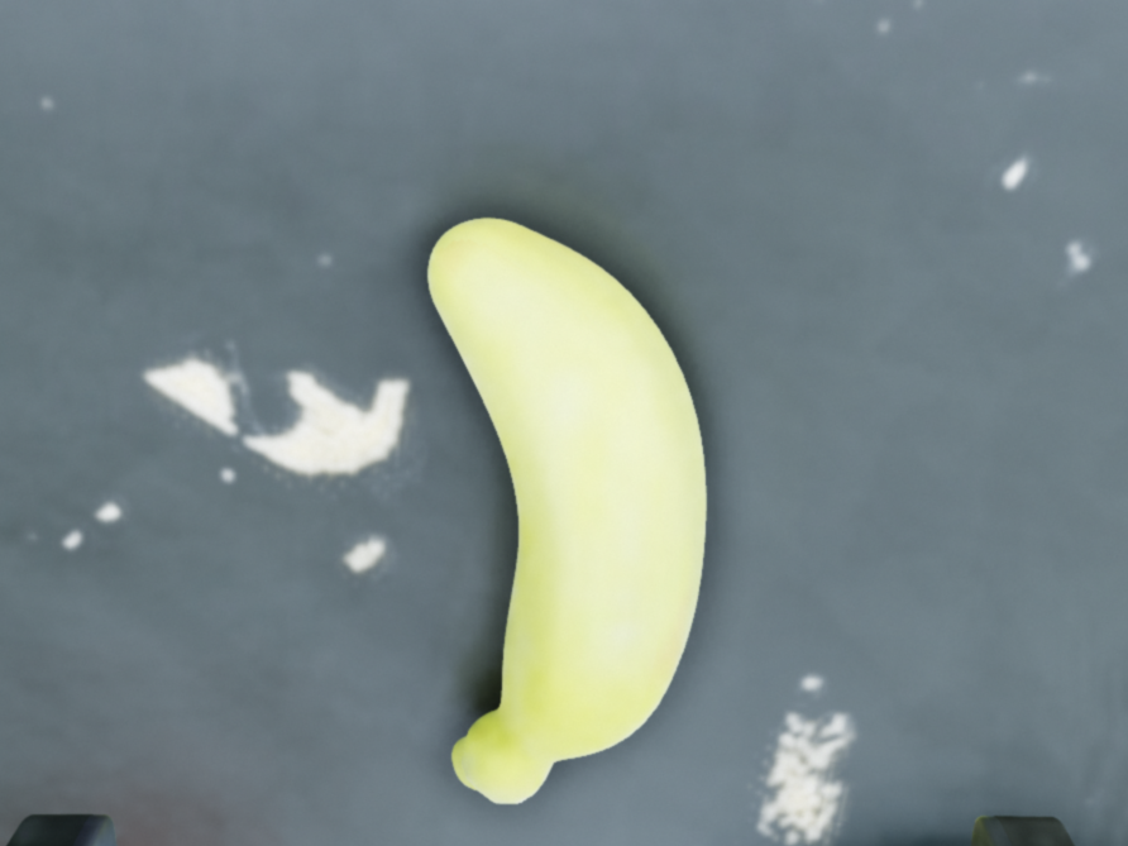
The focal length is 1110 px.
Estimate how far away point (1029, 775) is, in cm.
19.3
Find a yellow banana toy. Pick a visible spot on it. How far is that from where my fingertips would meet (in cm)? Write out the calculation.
Where the fingertips would meet: at (544, 824), depth ≈ 10.5 cm
Yellow banana toy: at (530, 318), depth ≈ 14.6 cm
Forward = object depth - fingertip depth = 14.6 - 10.5 = 4.1 cm
Right of the fingertips ≈ -0.2 cm
Down from the fingertips ≈ -4.7 cm
Distance = √(forward² + right² + down²) = √(4.1² + (-0.2)² + (-4.7)²) = 6.2 cm
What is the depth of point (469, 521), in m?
0.18
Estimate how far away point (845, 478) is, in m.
0.18
